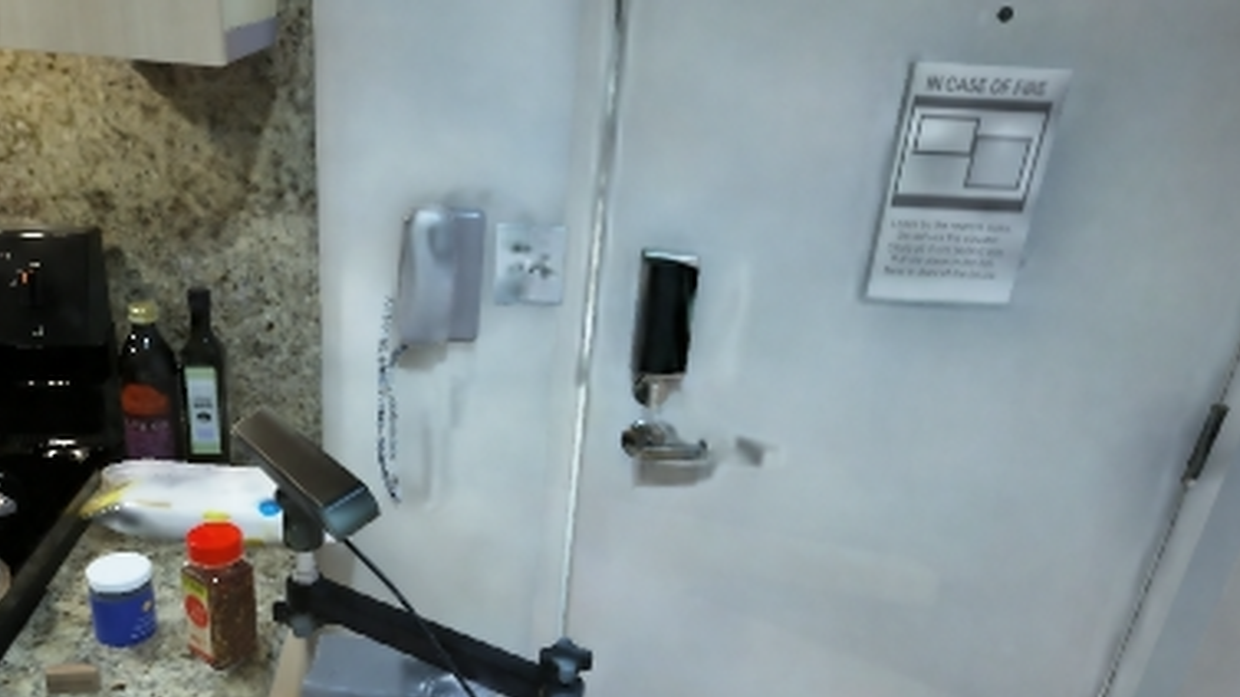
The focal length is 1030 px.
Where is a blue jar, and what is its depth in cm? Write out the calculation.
Position in the image: (123, 609)
Edge pixels: (92, 618), (154, 611)
Size in pixels = sqrt((154 - 92)^2 + (618 - 611)^2) = 62 px
Real size: about 6.4 cm
Depth = focal length * real size / size in pixels = 1030 * 6.4 / 62 = 106.3 cm
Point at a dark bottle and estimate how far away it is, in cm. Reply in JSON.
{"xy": [212, 386], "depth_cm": 139.7}
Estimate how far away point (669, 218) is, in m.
1.386
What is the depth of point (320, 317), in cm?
144.7
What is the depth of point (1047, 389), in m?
1.504
